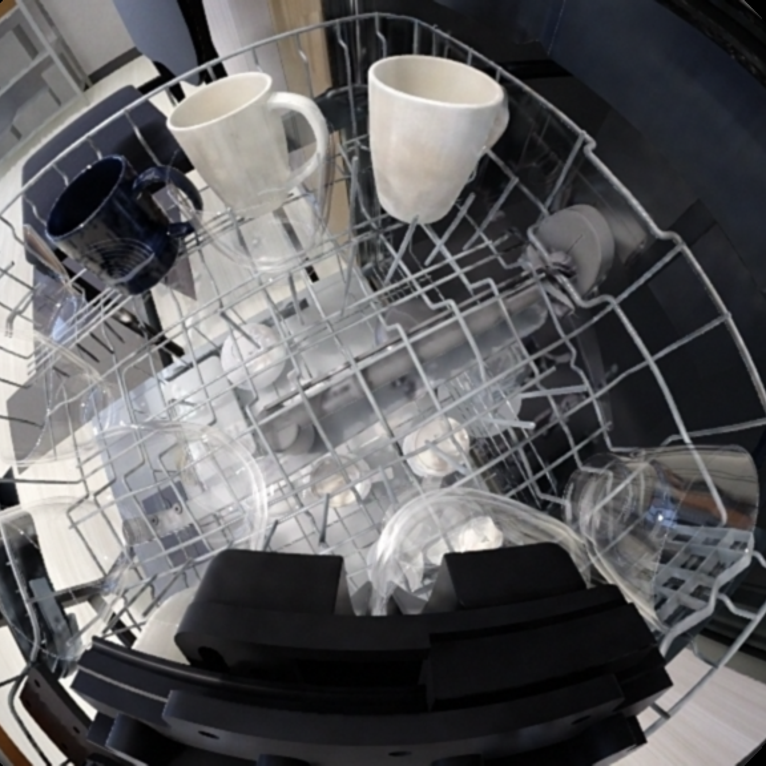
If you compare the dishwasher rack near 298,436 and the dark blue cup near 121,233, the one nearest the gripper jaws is the dishwasher rack.
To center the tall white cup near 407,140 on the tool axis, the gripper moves 1.9 centimetres right and 20.8 centimetres up.
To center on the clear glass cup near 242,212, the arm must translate left.
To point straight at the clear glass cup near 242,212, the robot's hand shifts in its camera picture up.
